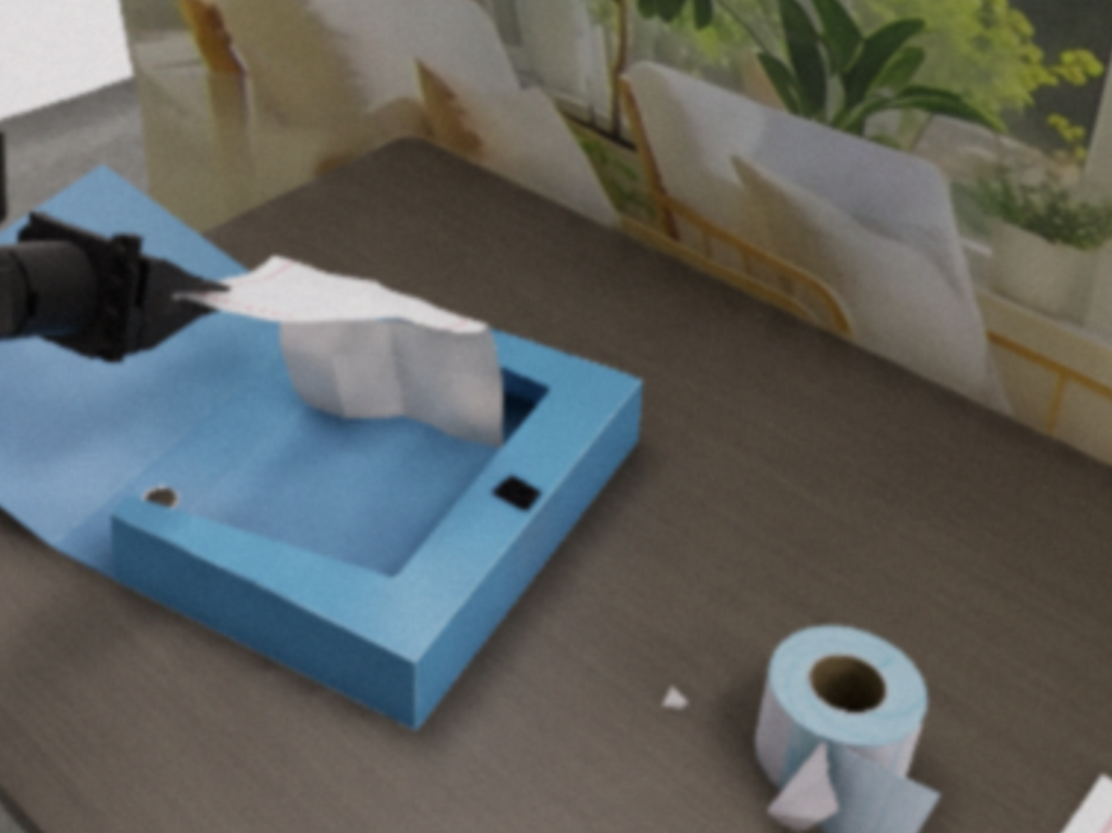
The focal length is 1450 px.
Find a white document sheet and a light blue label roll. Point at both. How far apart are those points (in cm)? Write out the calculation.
White document sheet: pixel (433, 384), depth ≈ 105.5 cm
Light blue label roll: pixel (866, 772), depth ≈ 77.9 cm
Difference in the image plane ≈ 30.5 cm
Depth difference = 105.5 - 77.9 = 27.6 cm
Distance = sqrt(difference in the image plane^2 + depth difference^2) = sqrt(30.5^2 + 27.6^2) = 41.1 cm
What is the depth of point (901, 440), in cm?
109.0
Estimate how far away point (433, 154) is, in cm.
145.1
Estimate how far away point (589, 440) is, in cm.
99.9
